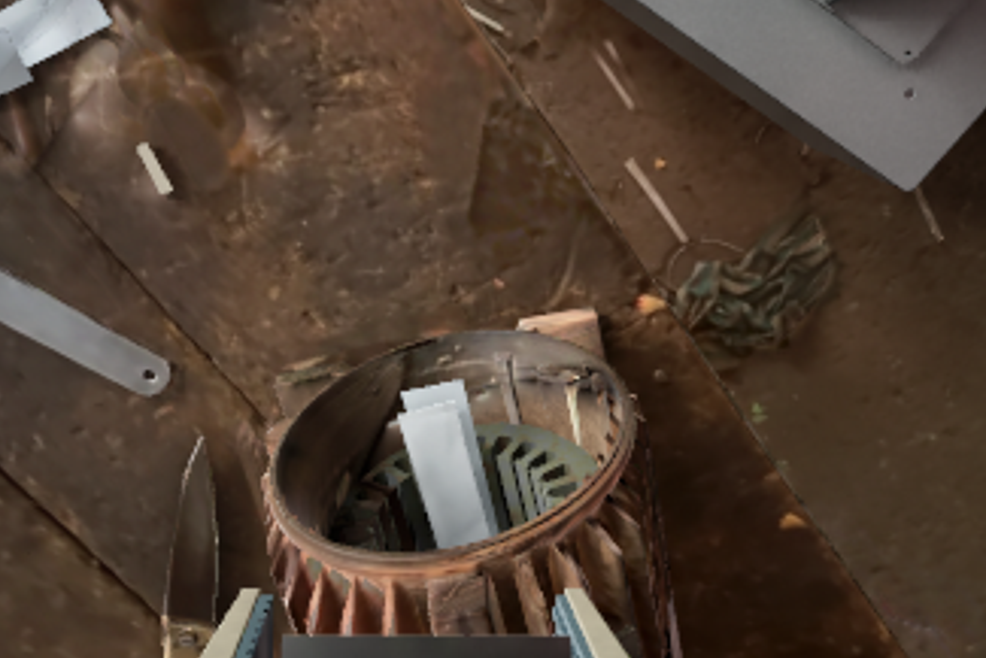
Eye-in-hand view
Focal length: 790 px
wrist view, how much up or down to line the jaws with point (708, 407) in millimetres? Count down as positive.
-5
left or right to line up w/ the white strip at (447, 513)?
right
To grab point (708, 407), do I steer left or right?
right
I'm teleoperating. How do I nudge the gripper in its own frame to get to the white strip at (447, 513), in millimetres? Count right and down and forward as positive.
[17, 29, 153]
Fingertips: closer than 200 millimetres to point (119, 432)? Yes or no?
no
